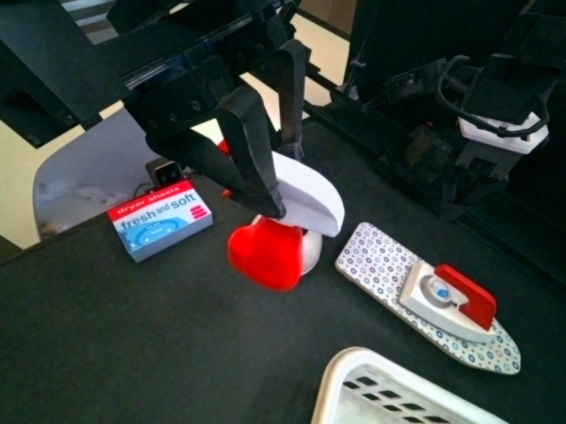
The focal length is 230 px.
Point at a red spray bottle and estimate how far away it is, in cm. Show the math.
Location: (281, 269)
Opposite edges: (228, 241), (302, 263)
Size in the image = sqrt((302 - 228)^2 + (263 - 241)^2) = 77 px
True size ≈ 7.2 cm
Distance from the camera = focal length * true size / size in the image = 230 * 7.2 / 77 = 21.5 cm
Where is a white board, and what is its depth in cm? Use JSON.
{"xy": [368, 270], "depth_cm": 35.8}
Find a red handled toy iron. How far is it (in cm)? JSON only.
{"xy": [436, 302], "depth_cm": 32.1}
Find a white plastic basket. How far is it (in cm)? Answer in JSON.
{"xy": [330, 401], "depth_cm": 19.3}
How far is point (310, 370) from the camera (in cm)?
30.0
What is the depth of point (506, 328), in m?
0.387
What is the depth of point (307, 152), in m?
0.551
